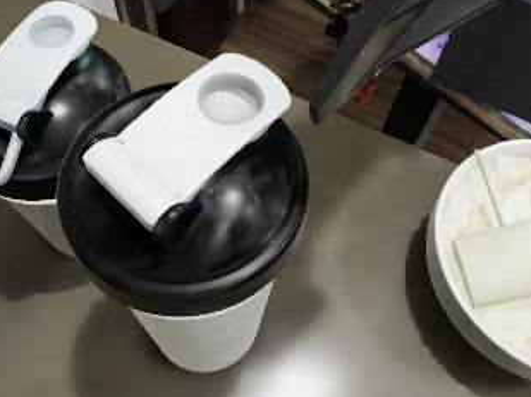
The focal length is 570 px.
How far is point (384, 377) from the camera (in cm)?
37.6
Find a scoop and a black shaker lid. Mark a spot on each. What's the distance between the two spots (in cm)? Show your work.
Scoop: pixel (497, 277), depth ≈ 33.6 cm
Black shaker lid: pixel (170, 208), depth ≈ 17.7 cm
Difference in the image plane ≈ 16.9 cm
Depth difference = 33.6 − 17.7 = 15.9 cm
Distance = √(difference in the image plane² + depth difference²) = √(16.9² + 15.9²) = 23.2 cm
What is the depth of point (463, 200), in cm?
39.6
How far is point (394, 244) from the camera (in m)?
0.426
